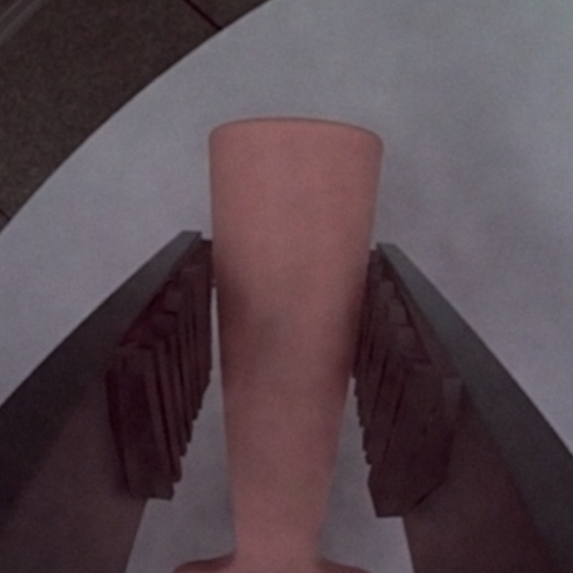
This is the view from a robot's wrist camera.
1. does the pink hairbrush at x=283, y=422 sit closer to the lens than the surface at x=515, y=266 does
Yes
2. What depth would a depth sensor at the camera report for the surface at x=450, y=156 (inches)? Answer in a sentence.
That's 5.1 in.
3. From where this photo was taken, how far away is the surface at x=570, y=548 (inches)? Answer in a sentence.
It's roughly 0.7 in from the lens.
